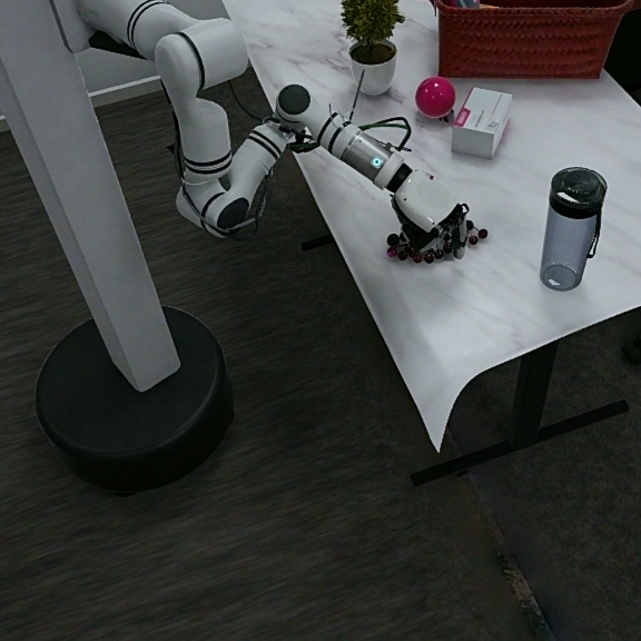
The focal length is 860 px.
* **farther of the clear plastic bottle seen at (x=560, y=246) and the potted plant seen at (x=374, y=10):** The potted plant
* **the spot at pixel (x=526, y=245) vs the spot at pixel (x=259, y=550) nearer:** The spot at pixel (x=526, y=245)
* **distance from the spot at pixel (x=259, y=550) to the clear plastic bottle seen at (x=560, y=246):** 1.01 m
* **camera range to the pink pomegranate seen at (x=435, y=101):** 1.65 m
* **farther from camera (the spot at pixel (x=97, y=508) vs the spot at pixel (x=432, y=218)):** The spot at pixel (x=97, y=508)
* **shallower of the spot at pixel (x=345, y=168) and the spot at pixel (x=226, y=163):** The spot at pixel (x=226, y=163)
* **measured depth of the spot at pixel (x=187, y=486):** 2.05 m
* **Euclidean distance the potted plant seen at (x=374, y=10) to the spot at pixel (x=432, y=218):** 0.51 m
